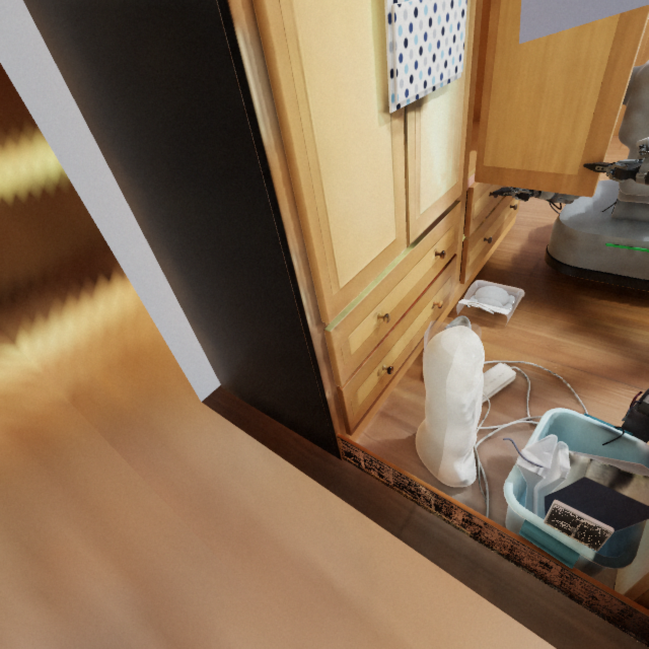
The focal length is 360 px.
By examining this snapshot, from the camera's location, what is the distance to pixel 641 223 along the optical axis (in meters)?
1.367

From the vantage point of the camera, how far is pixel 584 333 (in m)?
1.356

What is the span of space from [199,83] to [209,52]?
0.188ft

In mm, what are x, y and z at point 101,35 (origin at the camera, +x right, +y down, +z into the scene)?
(-385, -499, 631)

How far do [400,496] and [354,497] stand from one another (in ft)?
0.416

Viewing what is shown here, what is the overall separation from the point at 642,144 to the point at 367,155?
68.5 cm

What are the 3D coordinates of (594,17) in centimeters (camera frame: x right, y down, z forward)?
(20.9, -23.7, 28.2)

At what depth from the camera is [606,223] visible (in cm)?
141.3

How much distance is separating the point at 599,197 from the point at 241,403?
68.20 inches

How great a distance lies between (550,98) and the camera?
0.996 m

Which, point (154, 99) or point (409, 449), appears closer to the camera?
point (154, 99)

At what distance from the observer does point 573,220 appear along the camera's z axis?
4.871 ft

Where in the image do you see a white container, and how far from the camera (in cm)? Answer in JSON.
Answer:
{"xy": [507, 295], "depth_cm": 148.0}

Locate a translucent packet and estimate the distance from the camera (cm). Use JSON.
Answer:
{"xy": [535, 462], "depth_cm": 80.1}

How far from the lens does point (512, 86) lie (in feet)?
3.424

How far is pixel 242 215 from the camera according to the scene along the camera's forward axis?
2.259 ft

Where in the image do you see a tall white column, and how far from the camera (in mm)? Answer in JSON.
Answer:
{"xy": [457, 392], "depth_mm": 783}

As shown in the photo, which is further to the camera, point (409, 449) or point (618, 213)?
point (618, 213)

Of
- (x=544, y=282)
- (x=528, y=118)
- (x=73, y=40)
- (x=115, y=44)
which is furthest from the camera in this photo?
(x=544, y=282)

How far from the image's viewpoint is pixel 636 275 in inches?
54.69

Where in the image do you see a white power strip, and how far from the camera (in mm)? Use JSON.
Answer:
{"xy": [498, 373], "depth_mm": 1238}
